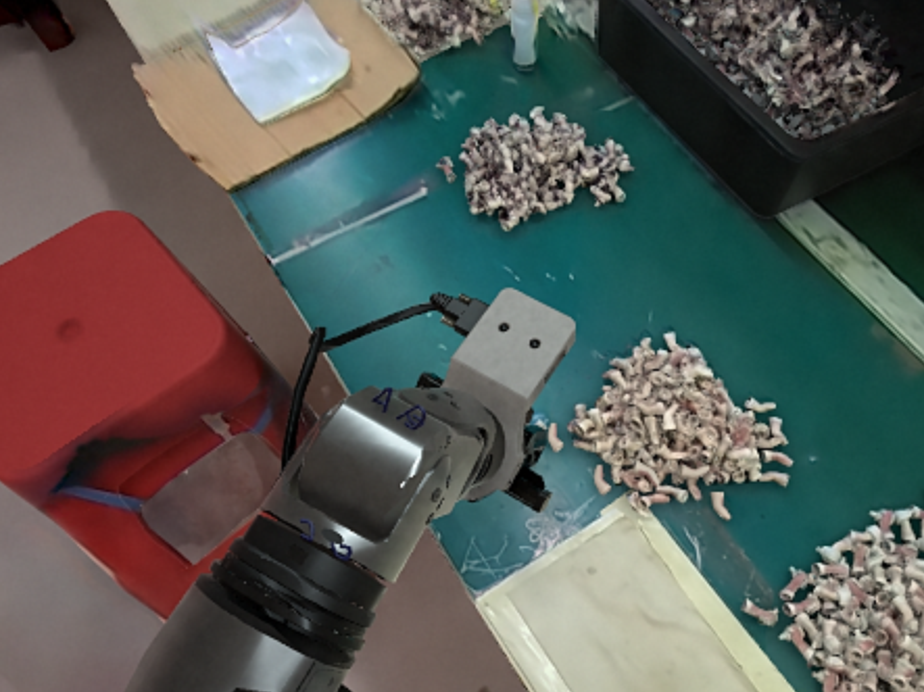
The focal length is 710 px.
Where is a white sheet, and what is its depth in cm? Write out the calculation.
Position in the image: (295, 44)
Endpoints: (229, 82), (329, 34)
Size in the image = √((329 − 229)² + (82 − 34)²) = 111 px
Real size ≈ 10.8 cm
Distance = focal length × real size ÷ size in the image = 710 × 10.8 ÷ 111 = 69.1 cm
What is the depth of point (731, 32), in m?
0.677
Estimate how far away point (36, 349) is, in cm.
78.8
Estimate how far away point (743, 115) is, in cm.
55.0
